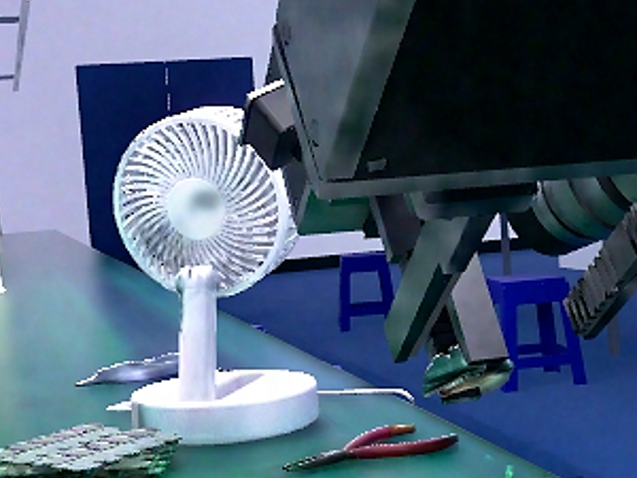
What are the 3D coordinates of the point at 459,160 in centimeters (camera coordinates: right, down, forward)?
(2.7, -1.5, 21.6)

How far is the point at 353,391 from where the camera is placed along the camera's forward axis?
3.373ft

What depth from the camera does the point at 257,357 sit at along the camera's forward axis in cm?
128.7

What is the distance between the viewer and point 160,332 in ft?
5.199

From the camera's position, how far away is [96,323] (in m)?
1.748

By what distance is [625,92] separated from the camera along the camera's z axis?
21.0cm

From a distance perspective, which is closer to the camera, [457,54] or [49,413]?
[457,54]

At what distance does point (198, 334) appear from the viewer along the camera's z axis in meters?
0.881

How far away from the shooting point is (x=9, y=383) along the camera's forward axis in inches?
48.57

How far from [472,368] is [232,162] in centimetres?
56.2

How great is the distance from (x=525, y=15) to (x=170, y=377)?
104.8 centimetres

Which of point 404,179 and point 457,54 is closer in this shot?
point 457,54

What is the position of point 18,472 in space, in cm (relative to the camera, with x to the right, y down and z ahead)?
(-20.1, 15.6, 75.2)

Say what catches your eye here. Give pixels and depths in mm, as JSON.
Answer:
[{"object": "white desk fan", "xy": [194, 215], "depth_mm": 894}]

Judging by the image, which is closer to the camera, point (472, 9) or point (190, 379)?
point (472, 9)

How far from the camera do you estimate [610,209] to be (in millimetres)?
604

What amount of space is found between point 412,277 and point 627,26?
12.1 centimetres

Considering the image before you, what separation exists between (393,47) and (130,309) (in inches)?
70.49
